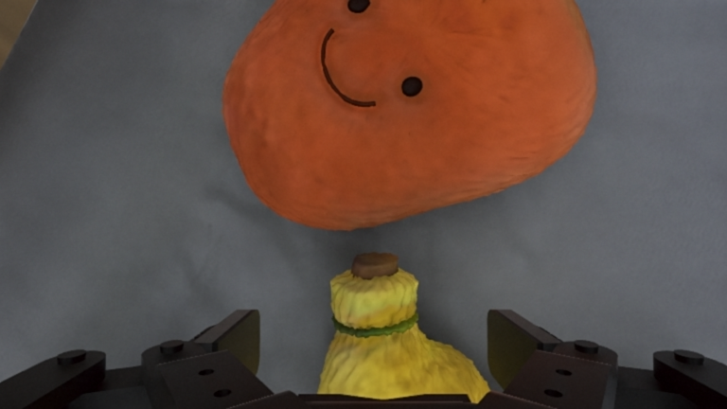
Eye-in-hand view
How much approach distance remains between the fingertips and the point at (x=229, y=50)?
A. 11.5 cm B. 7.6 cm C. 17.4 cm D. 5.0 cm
A. 11.5 cm
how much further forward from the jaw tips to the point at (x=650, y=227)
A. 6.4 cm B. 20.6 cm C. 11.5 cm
C. 11.5 cm
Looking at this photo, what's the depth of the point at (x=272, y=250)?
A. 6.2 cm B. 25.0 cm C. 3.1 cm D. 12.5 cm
B. 25.0 cm
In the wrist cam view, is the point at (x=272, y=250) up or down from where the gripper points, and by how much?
1.9 cm up
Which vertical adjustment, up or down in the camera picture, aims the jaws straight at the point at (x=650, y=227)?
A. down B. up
B. up
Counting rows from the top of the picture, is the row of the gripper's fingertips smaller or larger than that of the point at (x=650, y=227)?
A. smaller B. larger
B. larger
